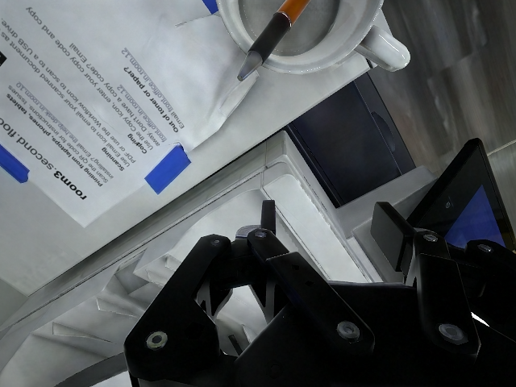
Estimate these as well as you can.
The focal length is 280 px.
Q1. Distance from the end of the fingers to the writing instrument near (269, 39), please. Roughly is fine.
A1. about 10 cm

Q2. Which way to the spot at (351, 62) from the tool tip, left or right?
A2. right

Q3. What's the distance between the gripper's fingertips and the spot at (129, 109)? Roughly is fine.
A3. about 22 cm

